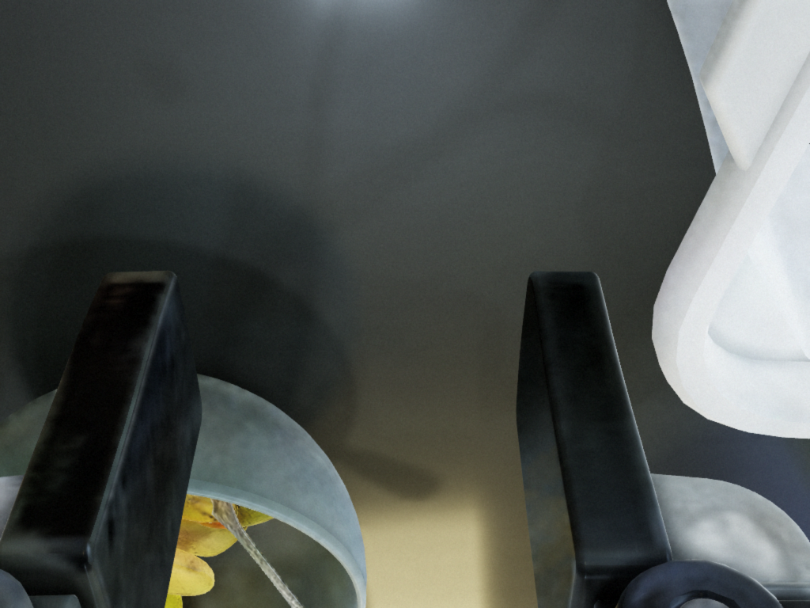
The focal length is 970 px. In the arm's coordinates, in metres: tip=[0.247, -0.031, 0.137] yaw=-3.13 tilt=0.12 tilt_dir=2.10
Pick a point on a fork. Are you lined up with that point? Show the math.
Fork: at (224, 510)
Spot straight below the gripper: above the image
Error right in the image ≈ -0.047 m
Error up in the image ≈ -0.196 m
Image right, in the arm's axes = (cos(yaw), sin(yaw)) = (cos(-3.13), sin(-3.13)) = (-1.000, -0.012)
Image up, in the arm's axes = (-sin(yaw), cos(yaw)) = (0.012, -1.000)
Move = error right × image right + error up × image up = -0.047 × (-1.000, -0.012) + (-0.196) × (0.012, -1.000) = (0.045, 0.197) m
Target = tip + move = (0.247, -0.031) + (0.045, 0.197) = (0.292, 0.166) m
Distance to move = √(0.045² + 0.197²) = 0.202 m
Lined up (within 0.02 m)? 0.202 ≥ 0.02, so no
